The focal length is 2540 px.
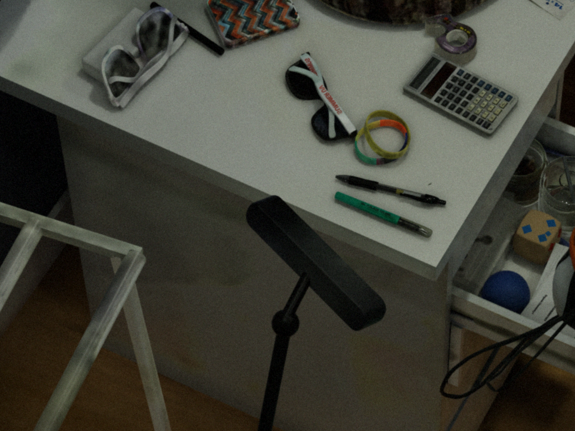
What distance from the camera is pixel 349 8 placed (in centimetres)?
331.0

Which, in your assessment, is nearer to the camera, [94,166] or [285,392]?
[94,166]

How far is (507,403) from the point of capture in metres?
3.845

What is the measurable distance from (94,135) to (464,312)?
0.552 meters

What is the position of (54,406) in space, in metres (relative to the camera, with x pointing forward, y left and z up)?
(2.699, 0.248, -0.203)

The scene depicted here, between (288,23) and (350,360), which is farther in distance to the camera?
(350,360)

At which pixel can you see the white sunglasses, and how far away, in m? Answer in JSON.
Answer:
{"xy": [119, 68], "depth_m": 3.258}

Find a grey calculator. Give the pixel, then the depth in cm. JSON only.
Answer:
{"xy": [452, 99], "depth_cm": 324.0}

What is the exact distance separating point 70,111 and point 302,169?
12.52 inches

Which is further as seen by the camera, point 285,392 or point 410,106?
point 285,392

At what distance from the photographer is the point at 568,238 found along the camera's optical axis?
3426 mm

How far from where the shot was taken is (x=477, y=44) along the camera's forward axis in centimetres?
330.2

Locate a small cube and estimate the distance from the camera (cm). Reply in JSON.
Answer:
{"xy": [532, 236], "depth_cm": 336.6}

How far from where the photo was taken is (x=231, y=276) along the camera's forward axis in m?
3.529

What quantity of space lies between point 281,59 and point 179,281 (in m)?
0.461

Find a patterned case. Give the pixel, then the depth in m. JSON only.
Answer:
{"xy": [241, 14], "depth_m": 3.319}

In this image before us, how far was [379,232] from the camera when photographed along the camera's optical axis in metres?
3.141

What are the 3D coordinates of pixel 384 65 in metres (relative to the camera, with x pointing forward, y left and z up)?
(3.287, -0.126, 0.195)

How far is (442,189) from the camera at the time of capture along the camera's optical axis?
3174 millimetres

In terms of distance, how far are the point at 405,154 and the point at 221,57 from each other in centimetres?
28.4

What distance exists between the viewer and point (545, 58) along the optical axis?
10.781ft
